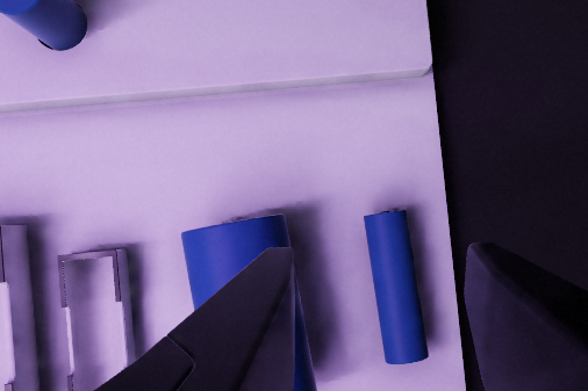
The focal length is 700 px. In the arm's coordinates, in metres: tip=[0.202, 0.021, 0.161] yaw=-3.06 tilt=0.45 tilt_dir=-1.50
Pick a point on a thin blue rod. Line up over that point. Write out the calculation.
Thin blue rod: pixel (403, 289)
Where the gripper would land: (342, 249)
Gap right in the picture ≈ 0.019 m
Gap up in the picture ≈ -0.013 m
Picture right, in the arm's axes = (cos(yaw), sin(yaw)) = (cos(-3.06), sin(-3.06)) = (-0.997, -0.082)
Picture up, in the arm's axes = (-sin(yaw), cos(yaw)) = (0.082, -0.997)
Move = gap right · picture right + gap up · picture up = 0.019 · (-0.997, -0.082) + (-0.013) · (0.082, -0.997) = (-0.020, 0.011) m
New position = tip + move = (0.202, 0.021) + (-0.020, 0.011) = (0.182, 0.032) m
Length of the move = √((-0.020)² + 0.011²) = 0.023 m
Lined up before moving (within 0.02 m)? 0.023 ≥ 0.02, so no
